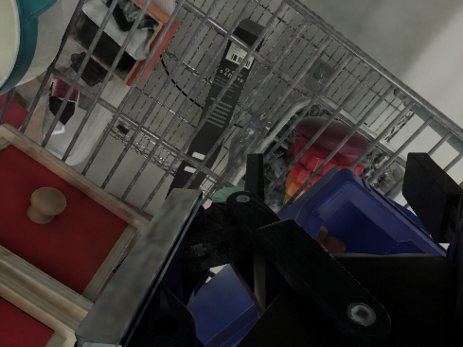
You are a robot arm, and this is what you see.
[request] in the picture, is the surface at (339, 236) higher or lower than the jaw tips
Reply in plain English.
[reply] In the picture, the surface at (339, 236) appears lower than the jaw tips.
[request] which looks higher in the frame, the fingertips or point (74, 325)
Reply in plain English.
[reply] In the frame, the fingertips appear higher than point (74, 325).
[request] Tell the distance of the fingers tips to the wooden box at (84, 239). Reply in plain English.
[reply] My estimate: 0.209 m.
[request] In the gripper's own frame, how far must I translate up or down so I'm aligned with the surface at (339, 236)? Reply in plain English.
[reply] You'd move 0.121 m down.
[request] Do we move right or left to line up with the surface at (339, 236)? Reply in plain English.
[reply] From what I can see, right.
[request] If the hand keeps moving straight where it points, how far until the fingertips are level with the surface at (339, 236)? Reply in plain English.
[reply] The surface at (339, 236): 0.109 m.
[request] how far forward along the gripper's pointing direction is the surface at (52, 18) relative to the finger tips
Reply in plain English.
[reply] 0.104 m from the fingertips.
